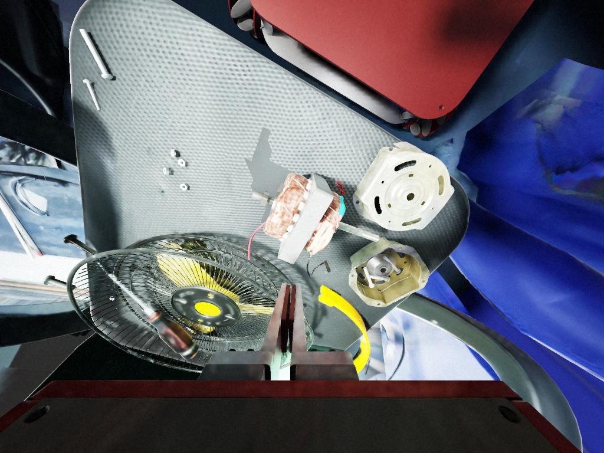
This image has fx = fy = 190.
Q: Quick check: fingertips to the yellow curved band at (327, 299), along the approach axis, how far? Tell me briefly.
A: 114 mm in the pointing direction.
Q: Quick check: fingertips to the fan component at (227, 306), along the approach axis, how far? Tell me briefly.
A: 110 mm in the pointing direction.
Q: Quick check: fingertips to the grey stator, along the approach axis, how far? Tell me briefly.
A: 19 mm in the pointing direction.
